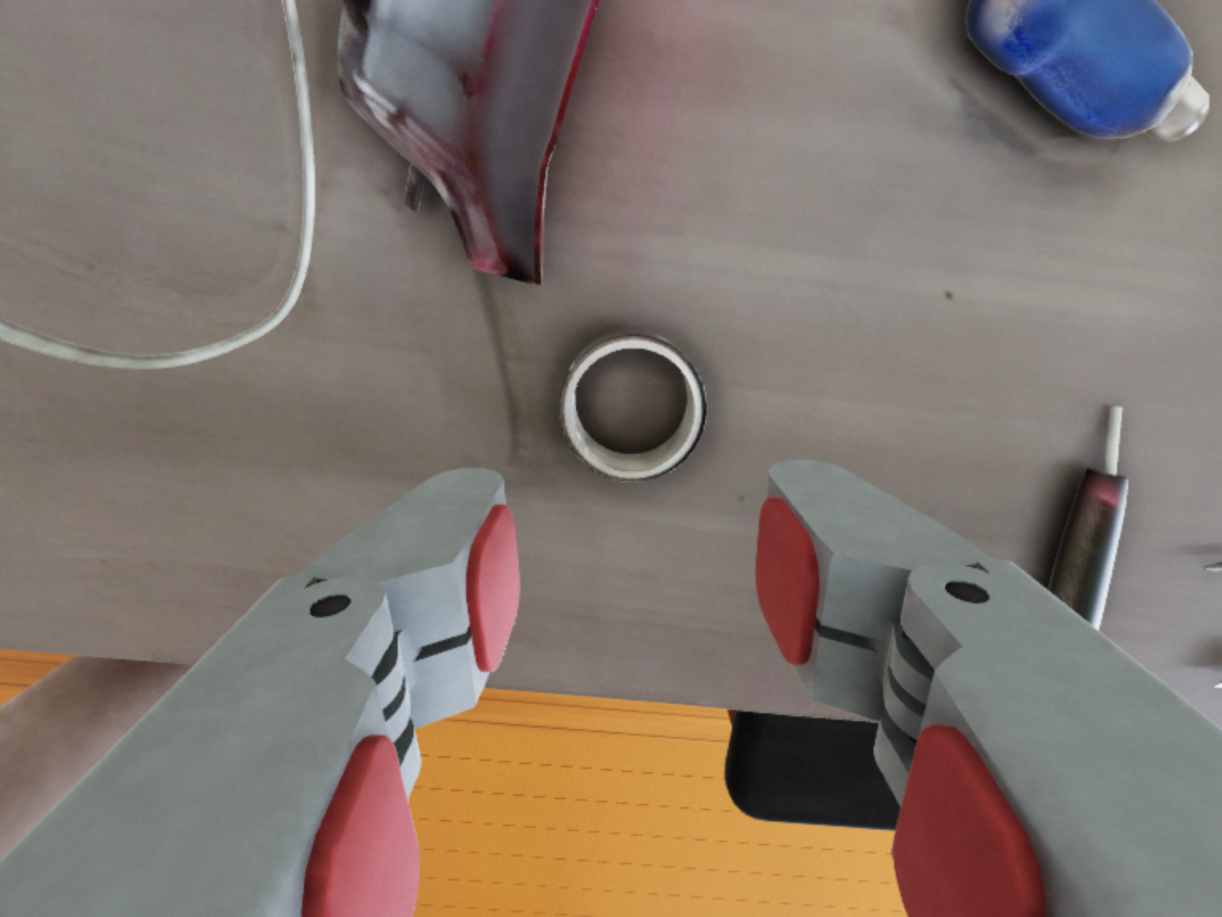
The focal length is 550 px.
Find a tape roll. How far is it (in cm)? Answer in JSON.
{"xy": [591, 457], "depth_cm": 17.9}
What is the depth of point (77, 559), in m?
0.211
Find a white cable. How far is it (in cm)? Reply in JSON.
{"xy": [10, 331], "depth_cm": 10.6}
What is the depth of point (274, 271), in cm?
18.0
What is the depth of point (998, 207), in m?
0.174
